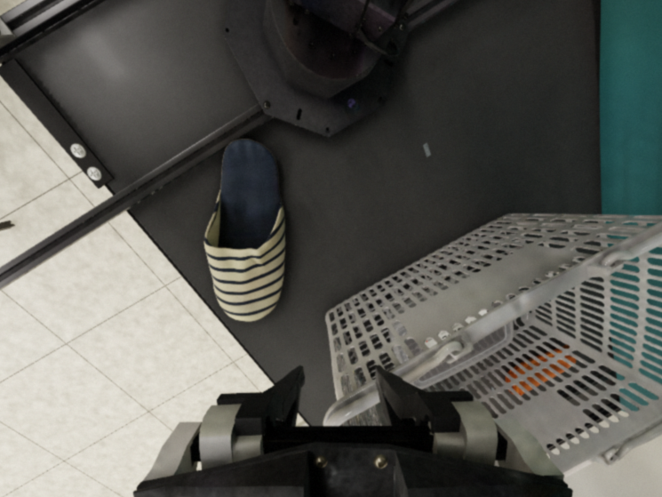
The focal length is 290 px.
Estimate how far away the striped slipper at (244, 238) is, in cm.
39.8
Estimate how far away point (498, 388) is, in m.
0.535
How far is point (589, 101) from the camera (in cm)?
47.7
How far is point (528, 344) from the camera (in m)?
0.573
